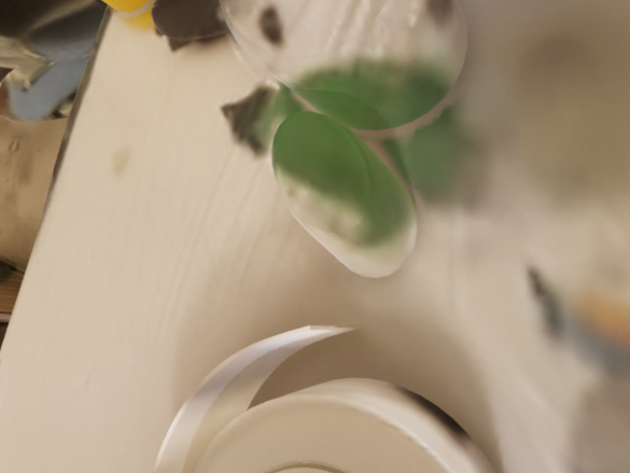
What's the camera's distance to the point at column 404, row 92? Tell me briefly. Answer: Estimated at 120 mm.
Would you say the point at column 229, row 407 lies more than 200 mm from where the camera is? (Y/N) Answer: N
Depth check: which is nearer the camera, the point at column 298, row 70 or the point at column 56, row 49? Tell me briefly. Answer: That would be the point at column 298, row 70.
